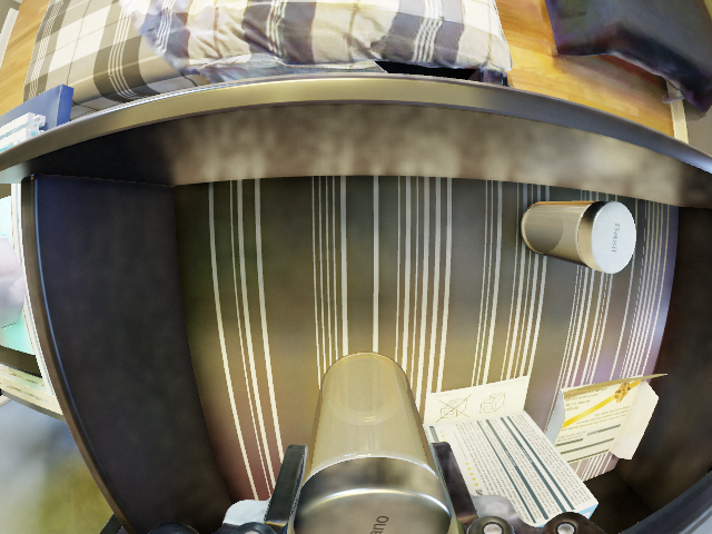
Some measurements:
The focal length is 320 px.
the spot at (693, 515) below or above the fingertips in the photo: below
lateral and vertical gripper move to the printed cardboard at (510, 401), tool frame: 14.2 centimeters right and 8.1 centimeters down
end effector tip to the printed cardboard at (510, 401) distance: 22.5 centimeters
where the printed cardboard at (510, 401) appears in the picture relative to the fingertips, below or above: above
